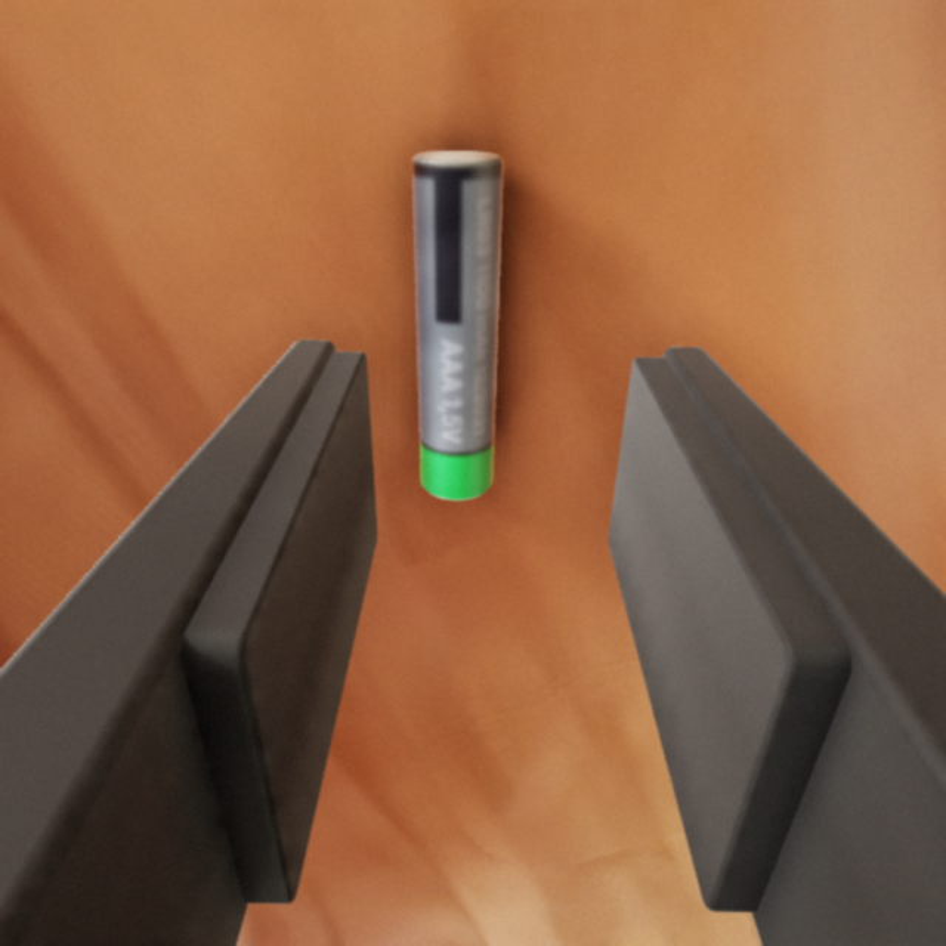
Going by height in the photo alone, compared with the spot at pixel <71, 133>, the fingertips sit lower.
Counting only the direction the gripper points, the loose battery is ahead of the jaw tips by 1.6 centimeters.
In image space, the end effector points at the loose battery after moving up.
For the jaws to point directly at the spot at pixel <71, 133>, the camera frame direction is up.
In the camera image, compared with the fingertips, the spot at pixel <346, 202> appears higher.
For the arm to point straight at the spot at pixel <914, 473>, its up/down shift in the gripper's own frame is 1.8 centimeters down.
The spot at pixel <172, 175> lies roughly 5.3 centimeters from the fingertips.
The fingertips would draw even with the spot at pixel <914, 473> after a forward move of 2.7 centimeters.
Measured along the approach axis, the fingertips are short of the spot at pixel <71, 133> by 2.6 centimeters.
